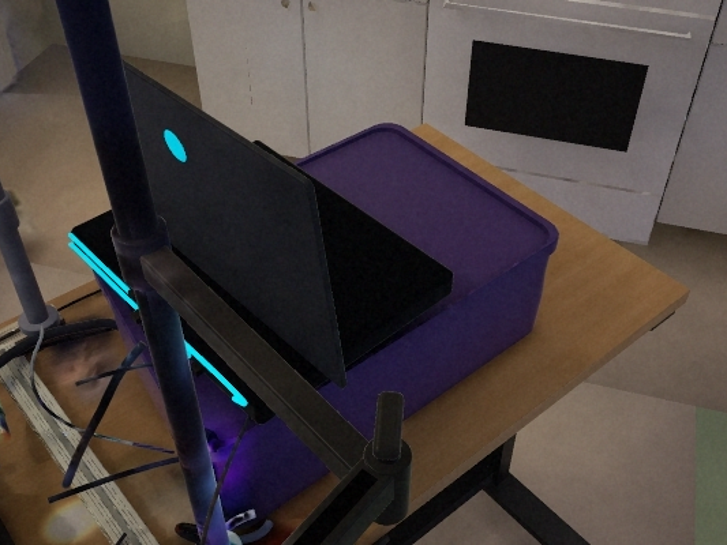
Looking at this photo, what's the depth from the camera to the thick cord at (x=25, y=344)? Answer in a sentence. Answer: The camera is 1135mm from the thick cord at (x=25, y=344).
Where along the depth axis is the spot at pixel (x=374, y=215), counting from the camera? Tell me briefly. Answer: Looks like 1159mm.
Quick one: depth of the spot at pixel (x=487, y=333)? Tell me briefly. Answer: Looks like 1130mm.
